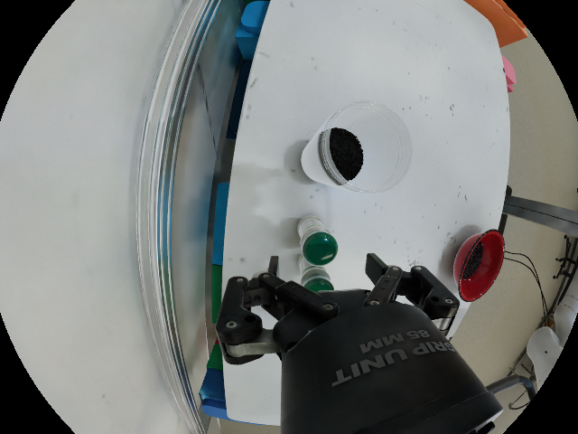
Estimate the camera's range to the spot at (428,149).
29.0 centimeters.
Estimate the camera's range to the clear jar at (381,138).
16.0 centimeters.
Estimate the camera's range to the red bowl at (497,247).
28.7 centimeters.
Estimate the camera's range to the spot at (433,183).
30.3 centimeters.
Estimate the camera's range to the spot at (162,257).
35.3 centimeters.
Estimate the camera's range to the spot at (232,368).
38.5 centimeters.
